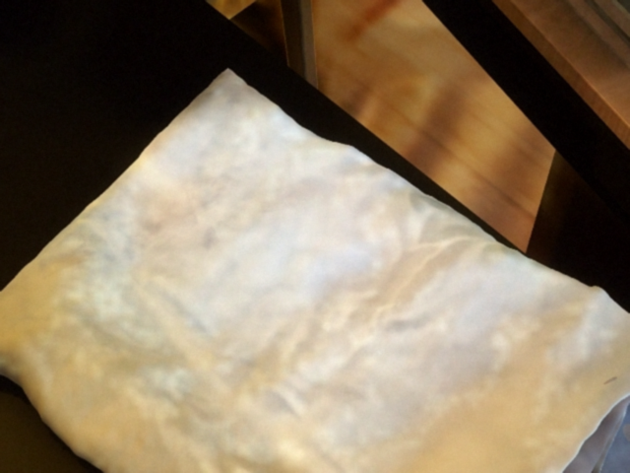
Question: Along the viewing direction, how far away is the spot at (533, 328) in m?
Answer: I'd say 0.901 m.

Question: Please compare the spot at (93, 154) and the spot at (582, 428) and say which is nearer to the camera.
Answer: Should be the spot at (582, 428).

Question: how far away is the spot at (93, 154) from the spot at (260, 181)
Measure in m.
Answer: They're about 0.106 m apart.

